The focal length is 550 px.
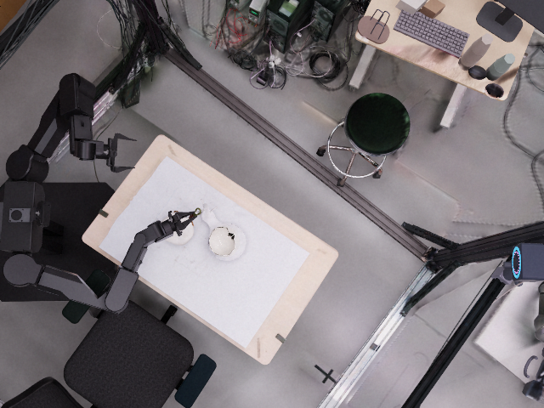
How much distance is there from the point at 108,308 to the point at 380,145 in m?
1.466

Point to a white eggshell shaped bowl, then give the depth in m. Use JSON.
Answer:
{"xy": [224, 239], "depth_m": 2.447}

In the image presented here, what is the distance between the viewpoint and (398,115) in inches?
107.86

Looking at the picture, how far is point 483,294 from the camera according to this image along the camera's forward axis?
214.0 centimetres

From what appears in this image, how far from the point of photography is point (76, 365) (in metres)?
2.516

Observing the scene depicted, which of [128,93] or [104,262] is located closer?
[104,262]

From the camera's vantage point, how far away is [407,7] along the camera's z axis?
267.2cm

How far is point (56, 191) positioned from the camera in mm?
2849

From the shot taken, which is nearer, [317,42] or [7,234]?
[7,234]

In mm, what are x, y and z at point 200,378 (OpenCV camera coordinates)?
(-300, 729, 2305)

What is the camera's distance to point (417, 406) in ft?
6.644

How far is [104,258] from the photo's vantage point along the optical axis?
2799 mm

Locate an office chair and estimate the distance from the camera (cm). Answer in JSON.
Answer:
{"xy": [114, 363], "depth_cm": 252.6}

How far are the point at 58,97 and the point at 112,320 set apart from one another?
1.050 m

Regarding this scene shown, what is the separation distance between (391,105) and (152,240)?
1359 mm

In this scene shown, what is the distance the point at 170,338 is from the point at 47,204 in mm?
886

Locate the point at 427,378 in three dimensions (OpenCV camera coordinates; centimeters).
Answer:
(57.8, 64.7, 204.6)

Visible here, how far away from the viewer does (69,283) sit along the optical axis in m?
2.102

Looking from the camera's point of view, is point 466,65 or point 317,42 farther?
point 317,42
